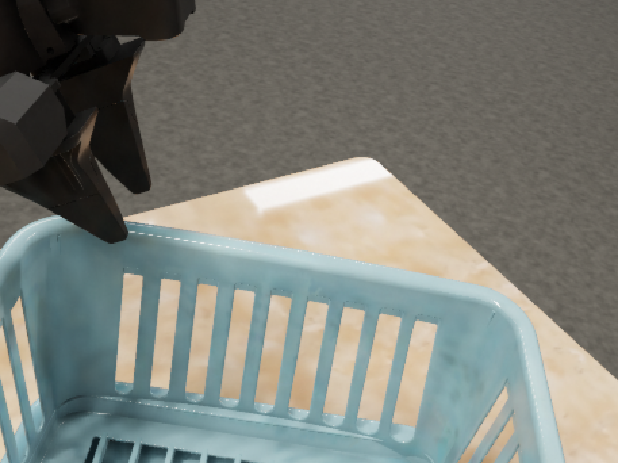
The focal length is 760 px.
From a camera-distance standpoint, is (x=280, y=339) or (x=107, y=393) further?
(x=280, y=339)

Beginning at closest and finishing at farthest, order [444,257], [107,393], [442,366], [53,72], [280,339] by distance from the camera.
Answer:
[53,72]
[442,366]
[107,393]
[280,339]
[444,257]

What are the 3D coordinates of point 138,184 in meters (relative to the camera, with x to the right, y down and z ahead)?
(-0.092, -0.025, 0.410)

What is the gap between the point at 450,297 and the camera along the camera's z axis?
0.402 metres

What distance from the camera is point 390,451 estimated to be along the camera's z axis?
0.476 metres

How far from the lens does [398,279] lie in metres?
0.402

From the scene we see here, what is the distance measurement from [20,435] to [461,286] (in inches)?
10.46

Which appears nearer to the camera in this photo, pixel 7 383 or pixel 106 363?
pixel 106 363

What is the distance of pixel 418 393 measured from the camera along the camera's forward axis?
58.9 centimetres

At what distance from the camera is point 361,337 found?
1.399ft

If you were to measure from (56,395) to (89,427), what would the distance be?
3.0cm

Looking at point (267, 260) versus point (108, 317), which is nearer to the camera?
point (267, 260)

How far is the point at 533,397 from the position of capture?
1.157ft

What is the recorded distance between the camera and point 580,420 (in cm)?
59.0

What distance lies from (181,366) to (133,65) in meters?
0.178

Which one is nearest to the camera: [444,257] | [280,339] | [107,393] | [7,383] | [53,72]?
[53,72]

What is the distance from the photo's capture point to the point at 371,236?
0.730 meters

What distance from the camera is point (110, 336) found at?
44.0 cm

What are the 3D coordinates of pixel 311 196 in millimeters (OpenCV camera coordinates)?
(3, -35, 765)

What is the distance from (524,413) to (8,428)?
0.260m

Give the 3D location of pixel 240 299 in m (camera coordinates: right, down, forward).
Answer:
(-0.058, 0.058, 0.641)

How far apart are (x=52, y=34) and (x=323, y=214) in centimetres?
45.4

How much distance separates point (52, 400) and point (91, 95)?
184 millimetres
